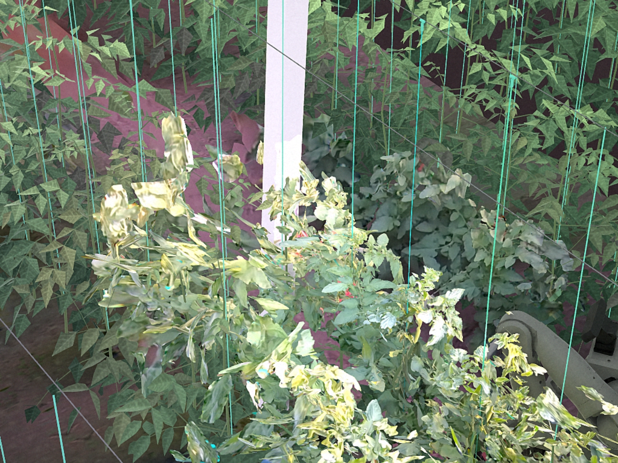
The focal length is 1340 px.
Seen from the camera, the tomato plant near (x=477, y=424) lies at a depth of 419 cm.
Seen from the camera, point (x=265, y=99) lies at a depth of 475 cm.
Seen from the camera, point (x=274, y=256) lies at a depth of 508 cm.
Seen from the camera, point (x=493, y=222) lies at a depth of 523 cm.
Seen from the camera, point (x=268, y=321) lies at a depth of 431 cm.
